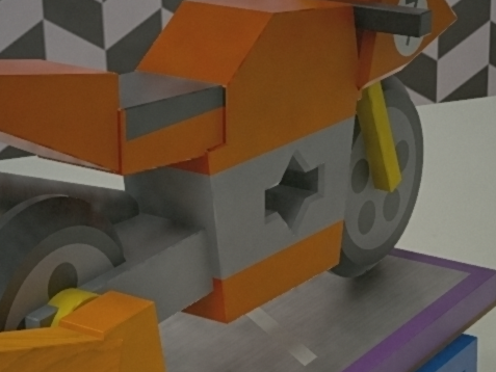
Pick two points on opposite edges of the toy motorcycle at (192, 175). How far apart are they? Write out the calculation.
Real size ≈ 5.8 cm
Opposite edges: (161, 32), (224, 323)
Size in pixels = sqrt((224 - 161)^2 + (323 - 32)^2) = 298 px
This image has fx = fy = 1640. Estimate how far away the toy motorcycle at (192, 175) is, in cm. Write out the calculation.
Distance = focal length * real size / size in pixels = 1640 * 5.8 / 298 = 31.9 cm
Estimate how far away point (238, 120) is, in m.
0.31
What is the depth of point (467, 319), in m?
0.38
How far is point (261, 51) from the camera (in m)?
0.31
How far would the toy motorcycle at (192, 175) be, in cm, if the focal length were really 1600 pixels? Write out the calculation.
Distance = focal length * real size / size in pixels = 1600 * 5.8 / 298 = 31.1 cm
